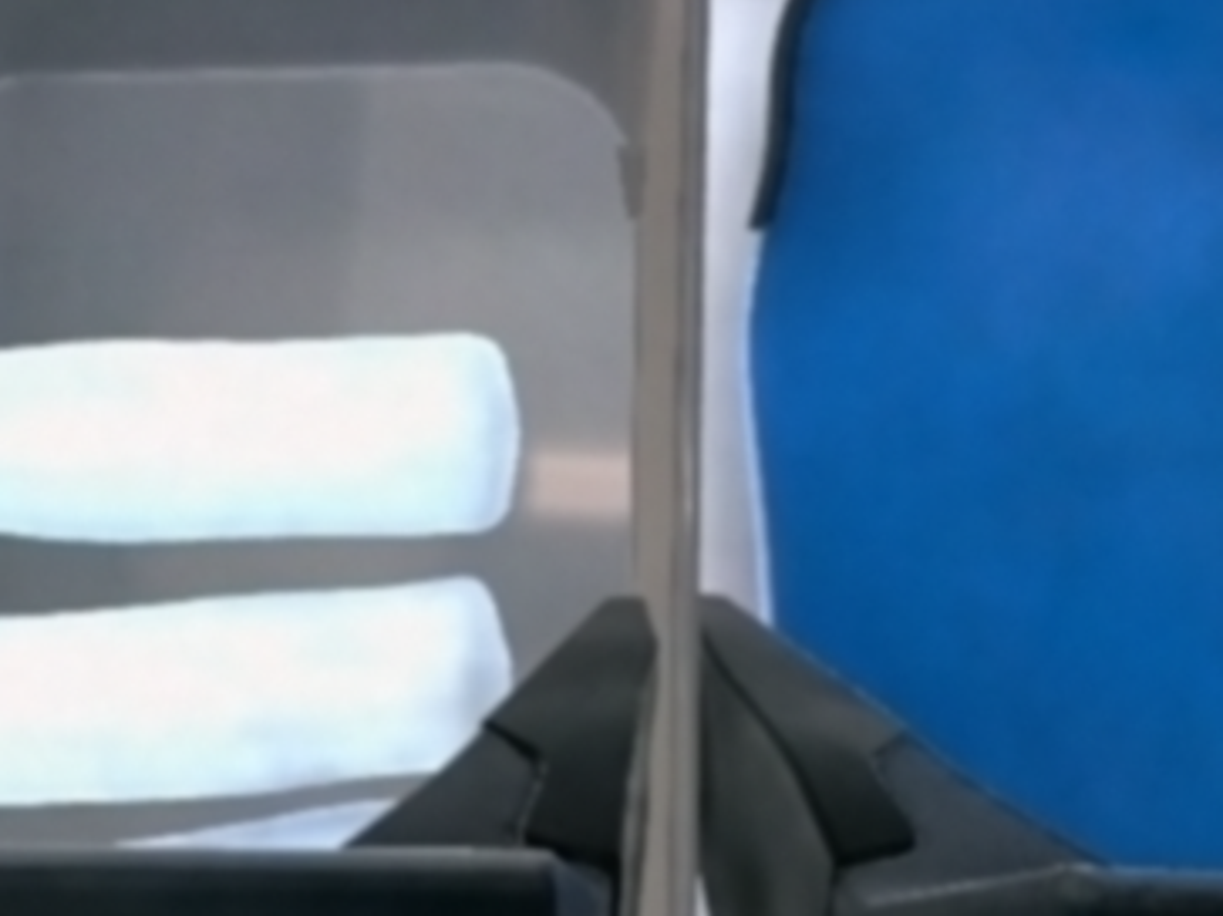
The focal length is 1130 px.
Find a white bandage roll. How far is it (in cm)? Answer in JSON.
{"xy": [85, 449], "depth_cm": 14.3}
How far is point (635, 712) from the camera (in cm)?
7.6
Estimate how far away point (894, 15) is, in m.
0.161
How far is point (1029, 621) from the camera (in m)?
0.141
